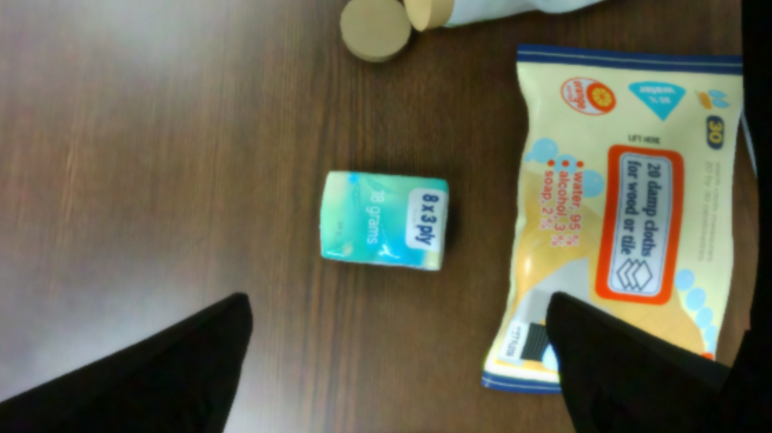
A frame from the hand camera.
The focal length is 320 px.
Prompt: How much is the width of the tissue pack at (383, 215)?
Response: 52mm

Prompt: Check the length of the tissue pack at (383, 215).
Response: 74mm

